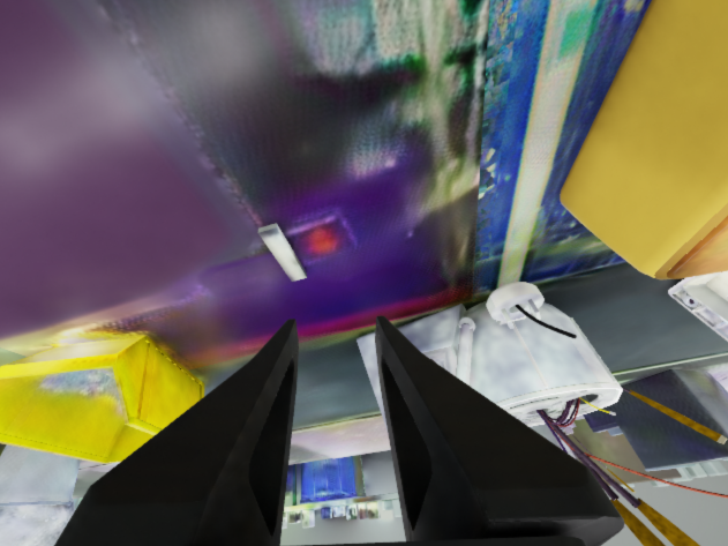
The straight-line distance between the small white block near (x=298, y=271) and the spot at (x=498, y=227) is 15.0 cm.
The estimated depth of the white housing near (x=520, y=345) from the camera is 23.4 cm.
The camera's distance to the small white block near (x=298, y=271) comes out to 21.6 cm.
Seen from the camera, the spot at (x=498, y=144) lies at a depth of 16.9 cm.
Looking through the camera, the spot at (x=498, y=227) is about 22.2 cm away.
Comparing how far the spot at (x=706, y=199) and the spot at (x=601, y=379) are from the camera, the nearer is the spot at (x=706, y=199).
